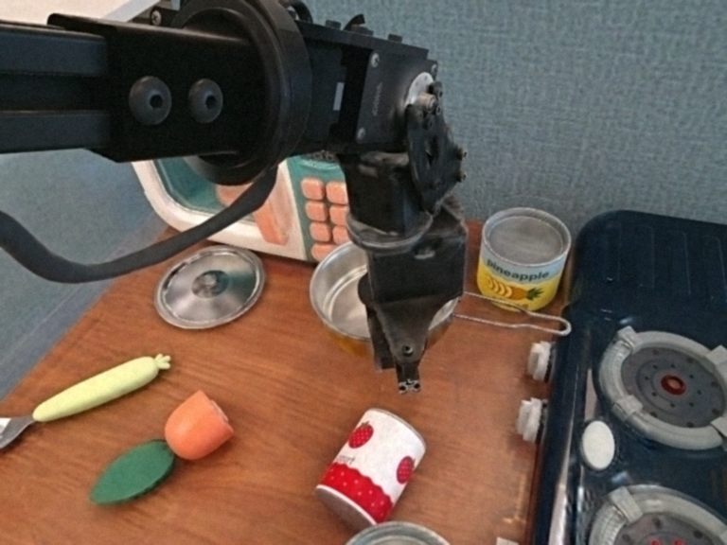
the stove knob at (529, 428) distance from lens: 0.33 m
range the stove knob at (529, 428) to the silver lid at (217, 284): 0.29 m
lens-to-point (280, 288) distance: 0.47 m
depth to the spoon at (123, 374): 0.40 m
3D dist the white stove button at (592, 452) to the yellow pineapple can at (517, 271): 0.14 m
